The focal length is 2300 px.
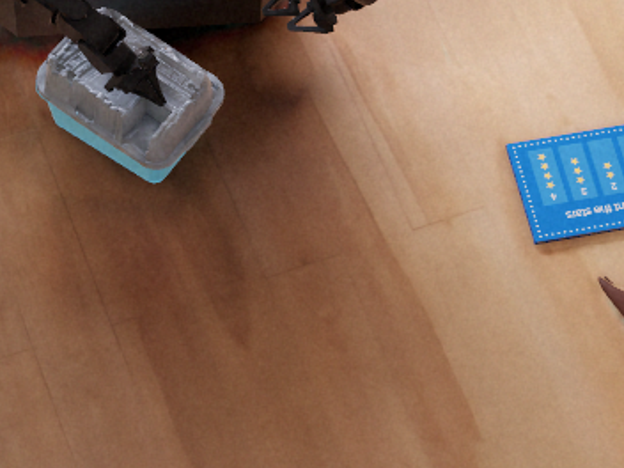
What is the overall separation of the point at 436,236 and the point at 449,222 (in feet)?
0.132

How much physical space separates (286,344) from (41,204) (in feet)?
1.809

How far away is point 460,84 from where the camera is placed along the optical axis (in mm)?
4603

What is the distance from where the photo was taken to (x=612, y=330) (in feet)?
14.328

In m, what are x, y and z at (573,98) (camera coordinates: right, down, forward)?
(0.520, -0.270, 4.603)

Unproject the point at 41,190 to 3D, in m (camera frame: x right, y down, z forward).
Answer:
(-0.522, -0.084, 4.436)

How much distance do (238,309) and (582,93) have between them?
84.2cm

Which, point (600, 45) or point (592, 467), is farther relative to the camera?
point (600, 45)

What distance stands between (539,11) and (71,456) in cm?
134.3

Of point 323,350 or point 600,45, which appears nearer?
point 323,350

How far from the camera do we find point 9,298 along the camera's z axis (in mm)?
4324

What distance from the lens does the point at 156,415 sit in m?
4.231

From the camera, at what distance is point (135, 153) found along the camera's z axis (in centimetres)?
430.4

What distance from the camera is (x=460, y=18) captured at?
15.342 ft

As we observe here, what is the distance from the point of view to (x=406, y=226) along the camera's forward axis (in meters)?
4.446

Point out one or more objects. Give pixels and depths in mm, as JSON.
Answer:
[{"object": "blue picture book", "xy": [559, 190], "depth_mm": 4487}]

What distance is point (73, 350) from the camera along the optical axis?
14.051ft
